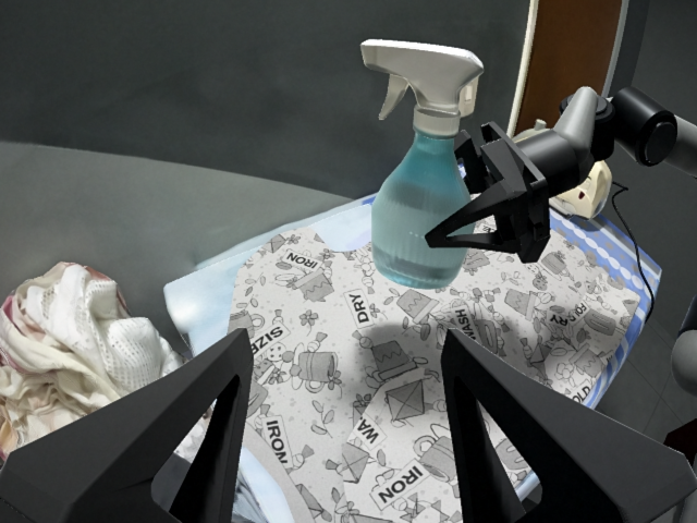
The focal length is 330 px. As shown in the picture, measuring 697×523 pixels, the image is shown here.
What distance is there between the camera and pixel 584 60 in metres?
0.732

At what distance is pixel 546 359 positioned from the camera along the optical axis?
14.23 inches

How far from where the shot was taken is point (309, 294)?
440 millimetres

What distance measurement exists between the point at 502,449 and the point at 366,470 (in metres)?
0.148

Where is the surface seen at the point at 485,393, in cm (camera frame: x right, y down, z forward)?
(3.1, 3.0, 6.5)

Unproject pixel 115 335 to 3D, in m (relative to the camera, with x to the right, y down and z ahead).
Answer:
(-0.324, 0.103, 0.371)

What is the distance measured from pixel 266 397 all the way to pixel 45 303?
0.310 meters

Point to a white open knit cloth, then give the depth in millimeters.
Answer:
(151, 357), 407 millimeters

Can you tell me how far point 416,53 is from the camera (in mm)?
181

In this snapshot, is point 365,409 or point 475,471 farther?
point 365,409

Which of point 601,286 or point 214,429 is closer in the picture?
point 214,429

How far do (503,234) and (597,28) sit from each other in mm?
1109

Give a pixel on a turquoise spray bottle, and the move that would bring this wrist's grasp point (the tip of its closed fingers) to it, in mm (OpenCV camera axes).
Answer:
(431, 165), offset (62, -97, 132)

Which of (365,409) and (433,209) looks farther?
(365,409)

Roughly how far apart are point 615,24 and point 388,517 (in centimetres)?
157.2

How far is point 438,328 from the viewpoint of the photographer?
15.84 inches

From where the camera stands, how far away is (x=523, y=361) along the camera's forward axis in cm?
36.4

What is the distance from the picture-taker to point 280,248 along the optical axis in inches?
19.66

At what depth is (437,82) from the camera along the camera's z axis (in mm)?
191
